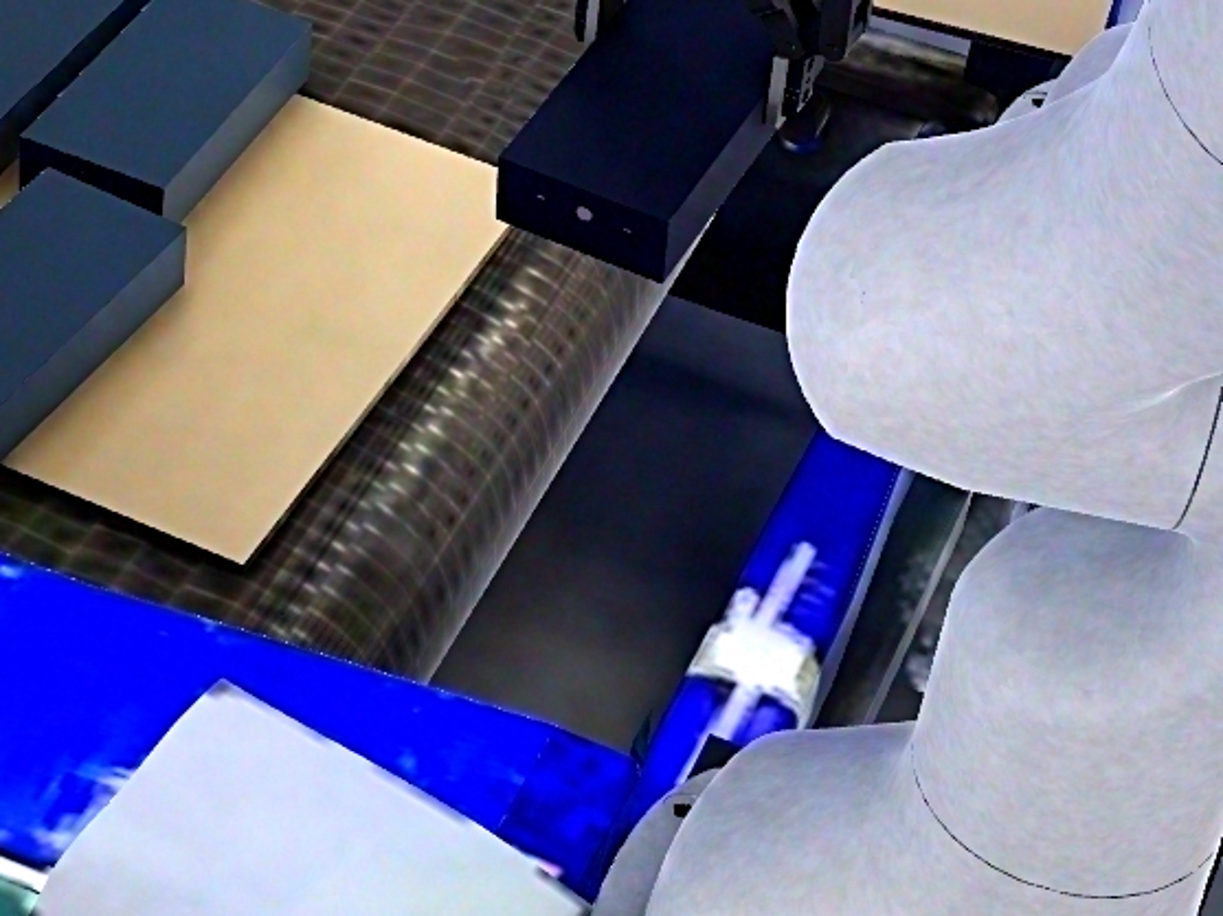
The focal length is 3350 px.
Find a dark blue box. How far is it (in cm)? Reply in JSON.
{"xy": [631, 121], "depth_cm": 135.8}
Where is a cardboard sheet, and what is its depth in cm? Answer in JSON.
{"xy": [266, 269], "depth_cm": 155.7}
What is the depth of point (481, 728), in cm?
134.3
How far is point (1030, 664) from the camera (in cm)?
107.9
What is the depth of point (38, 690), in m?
1.336
